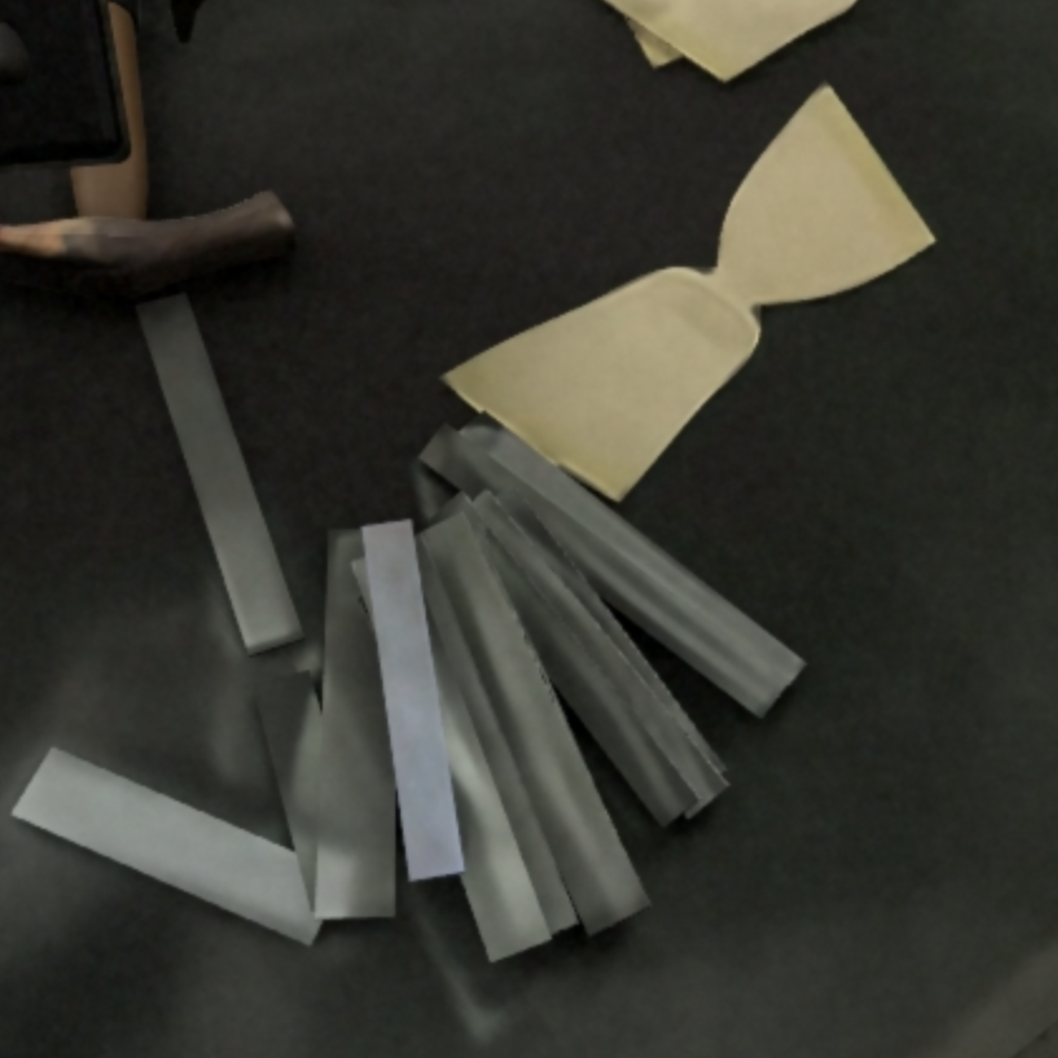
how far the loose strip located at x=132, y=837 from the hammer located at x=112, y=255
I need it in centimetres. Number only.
19.5
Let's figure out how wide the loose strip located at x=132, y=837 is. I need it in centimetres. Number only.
2.2
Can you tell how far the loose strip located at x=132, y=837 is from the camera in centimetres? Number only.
37.6
